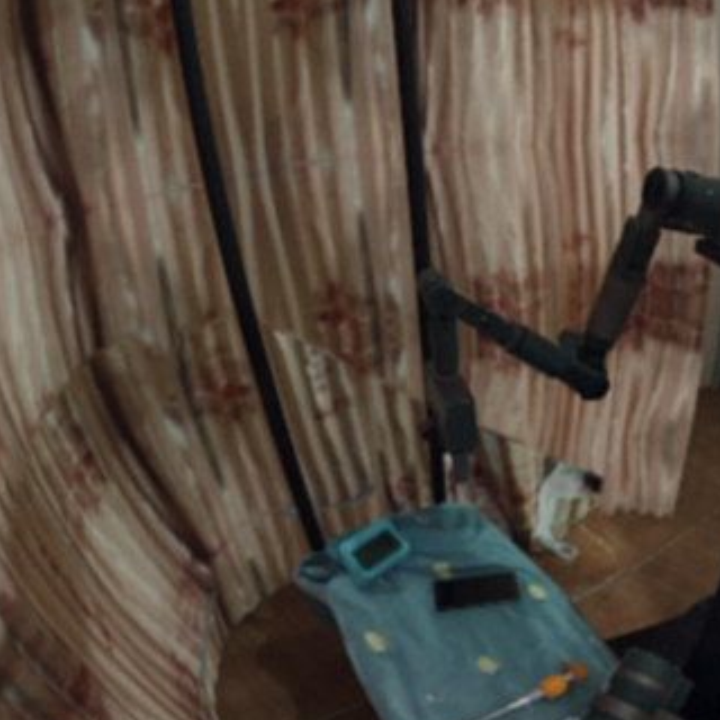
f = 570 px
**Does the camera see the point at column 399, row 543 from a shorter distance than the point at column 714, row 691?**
no

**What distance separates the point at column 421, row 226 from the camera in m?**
1.007m

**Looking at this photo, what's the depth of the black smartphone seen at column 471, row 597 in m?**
1.032m

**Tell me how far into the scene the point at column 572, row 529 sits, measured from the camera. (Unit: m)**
1.718m

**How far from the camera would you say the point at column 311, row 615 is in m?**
1.574m

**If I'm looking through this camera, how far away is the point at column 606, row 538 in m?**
1.650m

